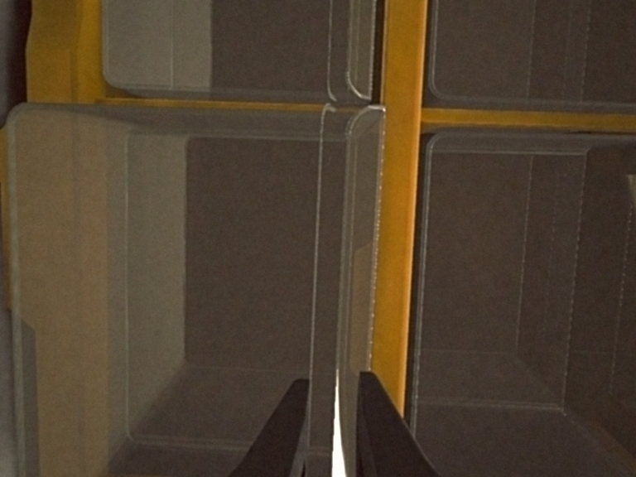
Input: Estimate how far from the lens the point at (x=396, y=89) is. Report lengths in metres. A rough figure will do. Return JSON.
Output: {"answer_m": 0.16}
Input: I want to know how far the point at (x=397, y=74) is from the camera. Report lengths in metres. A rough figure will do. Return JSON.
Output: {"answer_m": 0.16}
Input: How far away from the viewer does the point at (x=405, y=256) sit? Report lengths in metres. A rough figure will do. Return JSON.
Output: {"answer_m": 0.16}
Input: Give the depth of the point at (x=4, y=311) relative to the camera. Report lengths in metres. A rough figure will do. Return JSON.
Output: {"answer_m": 0.16}
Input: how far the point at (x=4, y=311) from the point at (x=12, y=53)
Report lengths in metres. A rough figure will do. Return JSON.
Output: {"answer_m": 0.08}
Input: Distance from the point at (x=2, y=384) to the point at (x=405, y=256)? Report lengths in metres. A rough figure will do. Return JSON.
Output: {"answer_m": 0.12}
